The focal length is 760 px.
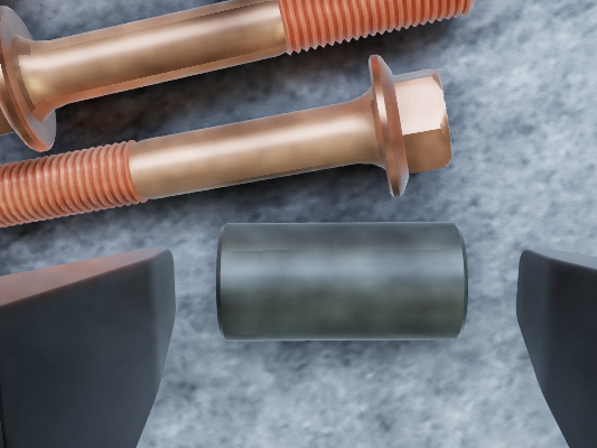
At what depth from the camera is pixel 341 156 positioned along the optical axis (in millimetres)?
107

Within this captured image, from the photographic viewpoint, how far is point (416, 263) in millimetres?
108

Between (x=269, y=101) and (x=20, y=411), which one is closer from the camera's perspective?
(x=20, y=411)

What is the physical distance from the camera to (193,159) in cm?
10.9

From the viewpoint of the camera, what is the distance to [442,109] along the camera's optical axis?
102 millimetres

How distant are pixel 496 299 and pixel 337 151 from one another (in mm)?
41

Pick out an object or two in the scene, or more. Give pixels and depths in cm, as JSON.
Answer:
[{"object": "copper bolt", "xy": [217, 158], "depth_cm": 10.9}]

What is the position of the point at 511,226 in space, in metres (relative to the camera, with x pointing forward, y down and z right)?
(0.124, 0.000, 0.035)

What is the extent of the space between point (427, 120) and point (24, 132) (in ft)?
0.18

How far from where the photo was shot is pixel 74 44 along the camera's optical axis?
0.344 feet

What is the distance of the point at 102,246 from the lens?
0.413 feet

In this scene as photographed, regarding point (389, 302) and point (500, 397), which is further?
point (500, 397)

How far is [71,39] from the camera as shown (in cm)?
10.6

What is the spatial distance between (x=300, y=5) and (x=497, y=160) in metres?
0.04

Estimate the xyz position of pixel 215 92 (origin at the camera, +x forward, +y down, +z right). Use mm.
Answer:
(119, -21, -13)

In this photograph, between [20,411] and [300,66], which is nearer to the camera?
[20,411]

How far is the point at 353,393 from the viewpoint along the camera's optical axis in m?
0.13
